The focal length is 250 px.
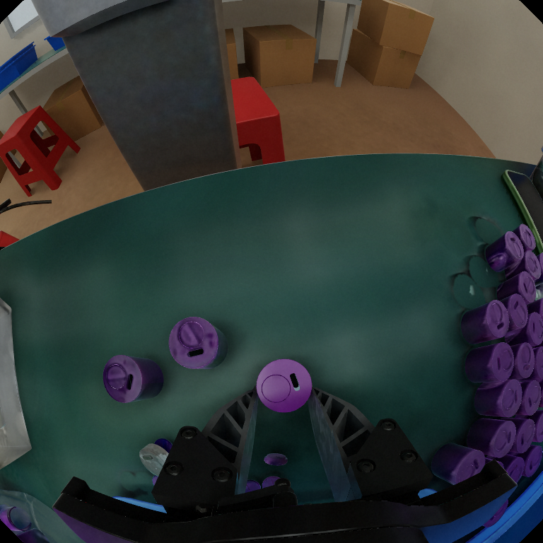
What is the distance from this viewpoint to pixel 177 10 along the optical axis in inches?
3.70

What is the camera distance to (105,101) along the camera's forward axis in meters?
0.147

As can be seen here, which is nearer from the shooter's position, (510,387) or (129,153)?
(510,387)

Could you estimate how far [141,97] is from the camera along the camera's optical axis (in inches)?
6.09

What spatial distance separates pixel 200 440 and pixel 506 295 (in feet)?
0.784

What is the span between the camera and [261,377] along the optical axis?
0.116 m

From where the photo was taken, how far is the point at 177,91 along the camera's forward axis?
0.521 feet

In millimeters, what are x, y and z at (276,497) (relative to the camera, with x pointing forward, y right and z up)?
(39, 1, -48)

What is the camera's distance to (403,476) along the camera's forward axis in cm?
4.8

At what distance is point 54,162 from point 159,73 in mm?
1725

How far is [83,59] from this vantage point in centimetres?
10.4

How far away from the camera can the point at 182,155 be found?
22.7cm

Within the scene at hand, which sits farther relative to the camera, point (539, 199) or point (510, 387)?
point (539, 199)

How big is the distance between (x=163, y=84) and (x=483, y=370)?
1.036 feet

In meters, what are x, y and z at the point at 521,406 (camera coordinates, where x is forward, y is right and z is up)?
(0.101, 0.185, -0.099)

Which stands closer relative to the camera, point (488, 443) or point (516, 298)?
point (488, 443)

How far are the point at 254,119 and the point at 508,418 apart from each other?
75.8cm
